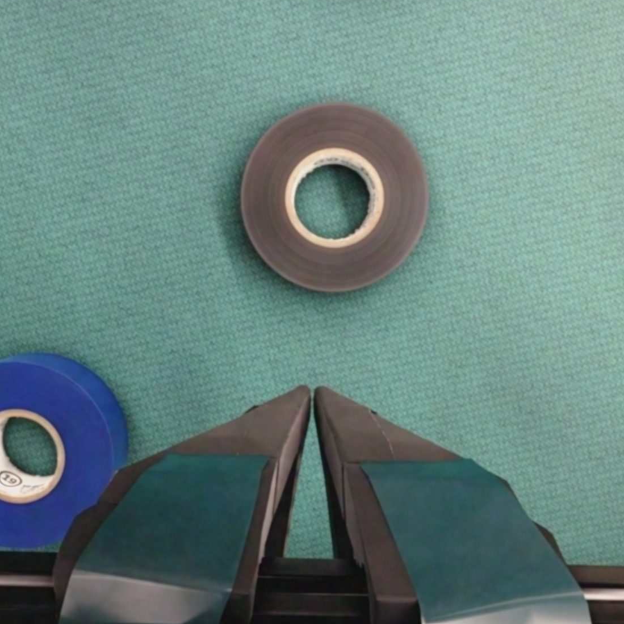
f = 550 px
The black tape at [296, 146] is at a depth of 20.4 cm.
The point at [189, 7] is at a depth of 21.6 cm.
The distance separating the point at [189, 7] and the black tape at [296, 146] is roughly 7.5 cm.
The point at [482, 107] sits 22.1 cm from the camera.
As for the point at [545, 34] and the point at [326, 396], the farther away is the point at [545, 34].
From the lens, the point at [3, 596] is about 8.0 cm away.
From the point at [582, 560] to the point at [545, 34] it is 22.0 cm.
